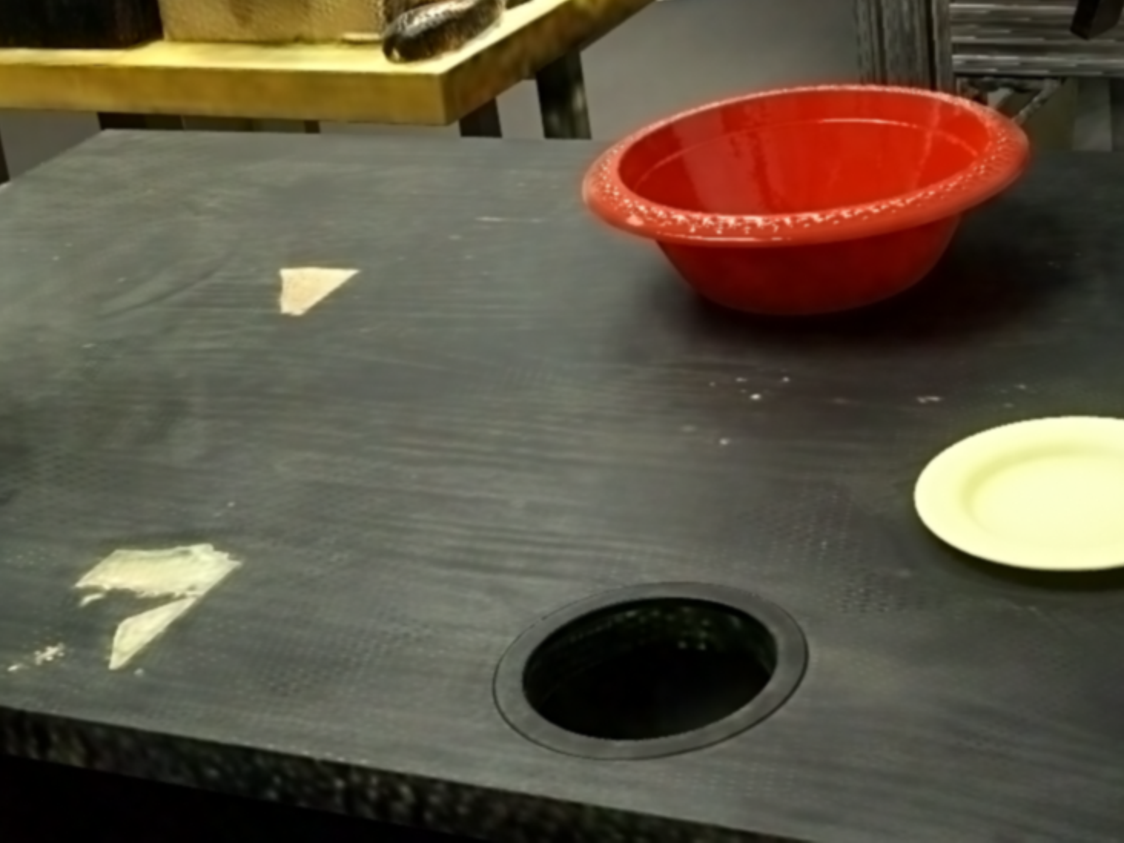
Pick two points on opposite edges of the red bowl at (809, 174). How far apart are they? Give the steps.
Real size ≈ 15.5 cm
Edges: (597, 217), (1008, 184)
Apparent size = √((1008 - 597)² + (217 - 184)²) = 412 px
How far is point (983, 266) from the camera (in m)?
0.820
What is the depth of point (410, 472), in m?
0.710
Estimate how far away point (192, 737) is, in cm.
57.3
